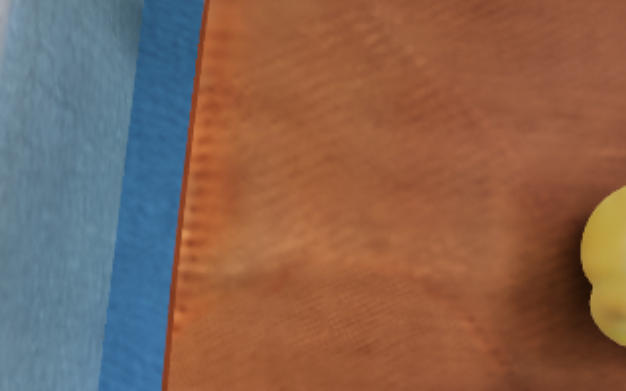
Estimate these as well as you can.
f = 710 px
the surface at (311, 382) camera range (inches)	7
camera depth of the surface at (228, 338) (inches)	7
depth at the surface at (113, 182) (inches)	15
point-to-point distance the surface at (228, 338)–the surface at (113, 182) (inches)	9
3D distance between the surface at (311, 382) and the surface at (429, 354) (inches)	1
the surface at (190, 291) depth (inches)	7
